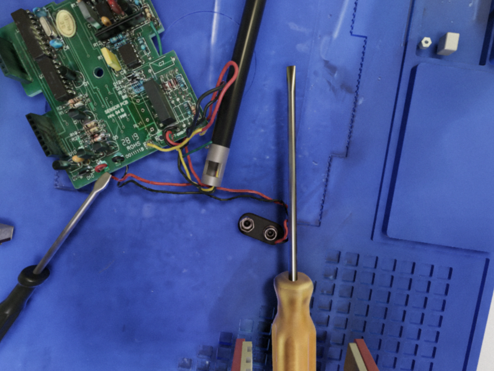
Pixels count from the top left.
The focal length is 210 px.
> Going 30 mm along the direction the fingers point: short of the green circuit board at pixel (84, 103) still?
Yes
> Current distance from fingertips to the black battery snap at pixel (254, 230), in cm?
Roughly 5.8 cm.
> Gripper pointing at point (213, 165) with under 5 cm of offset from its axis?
No
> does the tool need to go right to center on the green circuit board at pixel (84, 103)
No
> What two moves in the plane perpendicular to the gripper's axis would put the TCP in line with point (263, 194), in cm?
Shift 1.6 cm left and 6.4 cm up.
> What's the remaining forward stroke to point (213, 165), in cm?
Looks like 3.3 cm.
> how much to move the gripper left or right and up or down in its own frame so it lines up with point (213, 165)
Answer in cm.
You'd move 4.0 cm left and 7.9 cm up.
